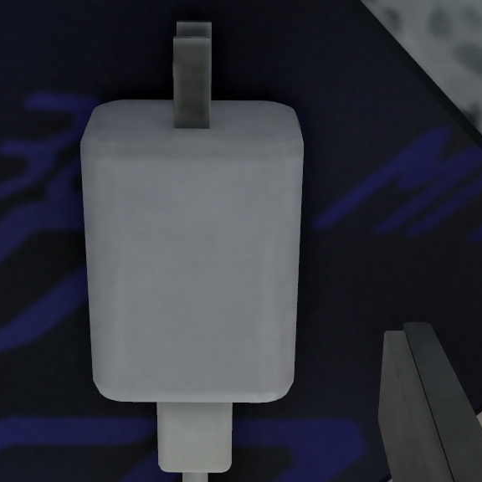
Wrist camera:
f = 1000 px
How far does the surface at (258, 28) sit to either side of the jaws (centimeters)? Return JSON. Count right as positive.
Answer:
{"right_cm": 1.3}
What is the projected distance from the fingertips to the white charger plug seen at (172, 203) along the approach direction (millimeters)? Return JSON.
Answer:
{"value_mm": 23}
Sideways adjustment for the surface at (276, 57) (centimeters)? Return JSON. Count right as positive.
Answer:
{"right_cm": 1.7}
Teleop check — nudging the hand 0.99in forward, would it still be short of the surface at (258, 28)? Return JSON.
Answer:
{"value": true}
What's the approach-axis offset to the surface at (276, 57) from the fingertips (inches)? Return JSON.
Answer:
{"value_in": 2.0}
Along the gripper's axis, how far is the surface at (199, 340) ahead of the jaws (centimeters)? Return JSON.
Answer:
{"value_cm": 2.2}
